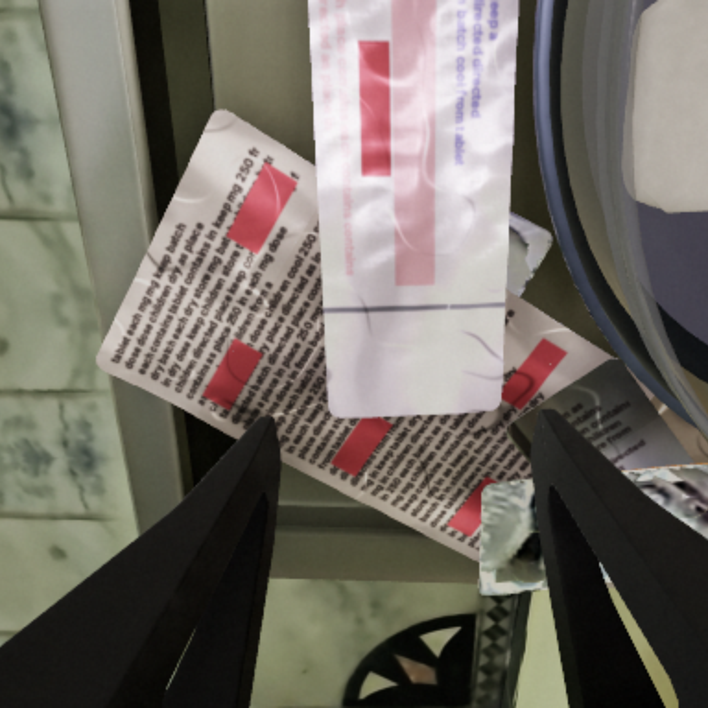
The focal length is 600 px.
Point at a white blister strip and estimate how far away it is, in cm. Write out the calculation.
Location: (404, 306)
Edge pixels: (318, 209), (508, 209)
Apparent size = 508 - 318 = 190 px
Physical size ≈ 4.2 cm
Depth = focal length × physical size / apparent size = 600 × 4.2 / 190 = 13.3 cm
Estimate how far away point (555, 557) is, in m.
0.107
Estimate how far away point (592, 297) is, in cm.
12.4
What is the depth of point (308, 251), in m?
0.139
